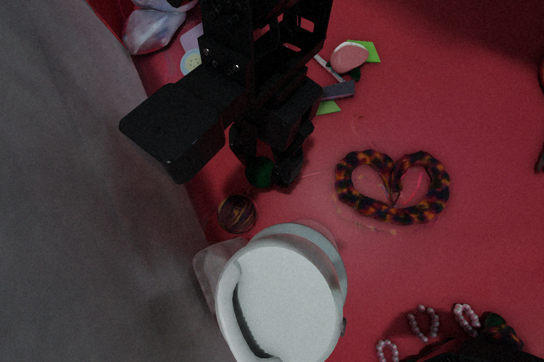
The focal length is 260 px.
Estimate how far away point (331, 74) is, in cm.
41.5
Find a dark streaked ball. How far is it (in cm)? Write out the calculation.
Location: (235, 211)
Opposite edges: (236, 194), (236, 233)
Apparent size = 233 - 194 = 39 px
Physical size ~ 5.6 cm
Distance = focal length * physical size / apparent size = 260 * 5.6 / 39 = 37.3 cm
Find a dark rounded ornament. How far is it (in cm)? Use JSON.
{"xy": [491, 321], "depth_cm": 31.2}
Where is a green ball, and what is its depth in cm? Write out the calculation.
Location: (257, 170)
Opposite edges: (256, 187), (261, 156)
Apparent size = sqrt((261 - 256)**2 + (187 - 156)**2) = 31 px
Physical size ~ 4.3 cm
Distance = focal length * physical size / apparent size = 260 * 4.3 / 31 = 36.1 cm
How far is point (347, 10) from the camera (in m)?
0.430
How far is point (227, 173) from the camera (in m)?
0.441
